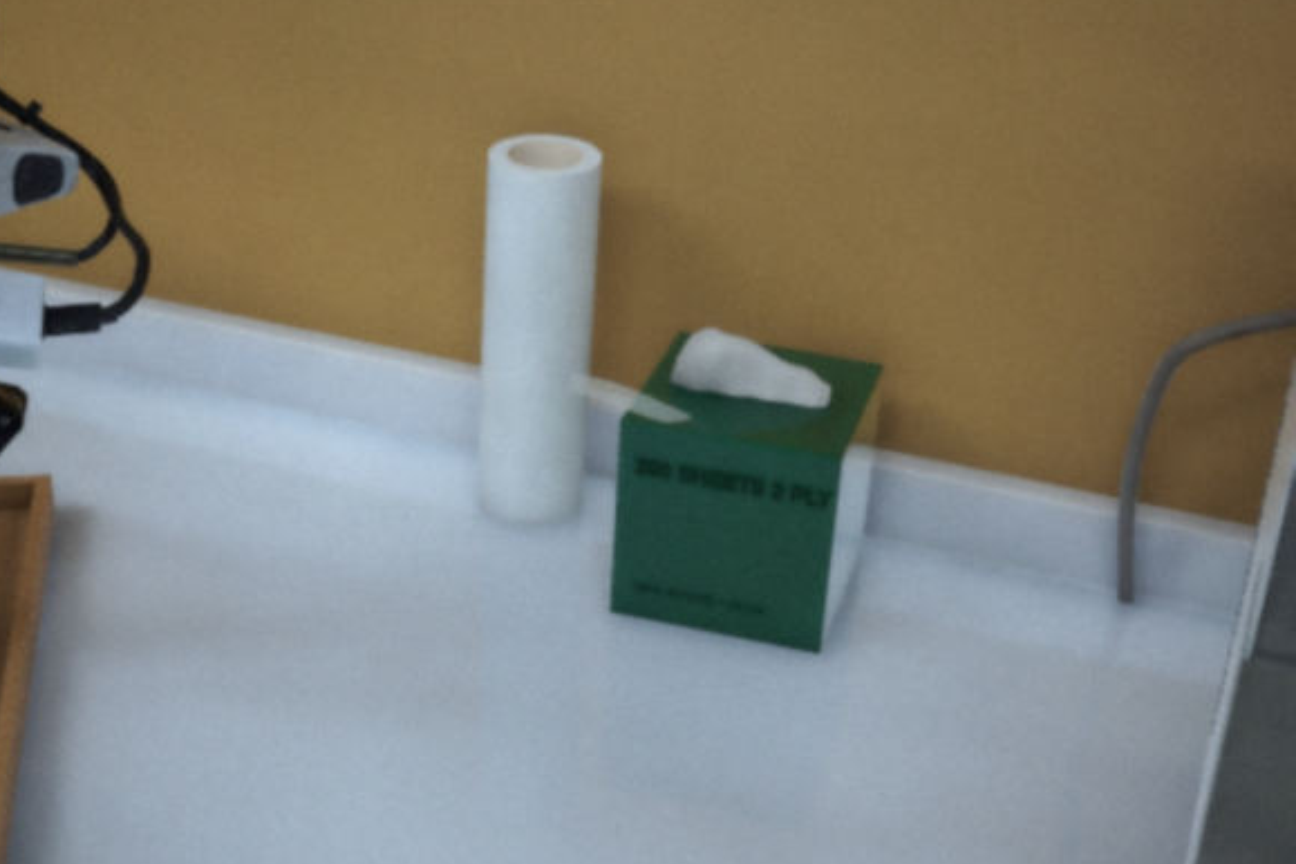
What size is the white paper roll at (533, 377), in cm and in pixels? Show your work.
True size ≈ 22.2 cm
Endpoints: (526, 525), (546, 134)
Size in pixels = √((546 − 526)² + (525 − 134)²) = 392 px
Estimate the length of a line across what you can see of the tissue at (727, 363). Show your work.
True size ≈ 7.3 cm
Endpoints: (678, 356), (819, 376)
Size in pixels = √((819 − 678)² + (376 − 356)²) = 142 px
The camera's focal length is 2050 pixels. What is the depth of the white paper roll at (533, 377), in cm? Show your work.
Distance from the camera = focal length × true size / size in pixels = 2050 × 22.2 / 392 = 116.1 cm
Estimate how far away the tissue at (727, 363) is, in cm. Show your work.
Distance from the camera = focal length × true size / size in pixels = 2050 × 7.3 / 142 = 105.4 cm
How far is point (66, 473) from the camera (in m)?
1.20
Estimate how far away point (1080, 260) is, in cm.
106.8
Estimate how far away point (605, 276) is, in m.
1.18
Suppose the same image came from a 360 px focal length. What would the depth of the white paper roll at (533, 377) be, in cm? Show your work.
Distance from the camera = focal length × true size / size in pixels = 360 × 22.2 / 392 = 20.4 cm
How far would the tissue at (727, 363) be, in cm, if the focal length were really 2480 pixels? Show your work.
Distance from the camera = focal length × true size / size in pixels = 2480 × 7.3 / 142 = 127.5 cm
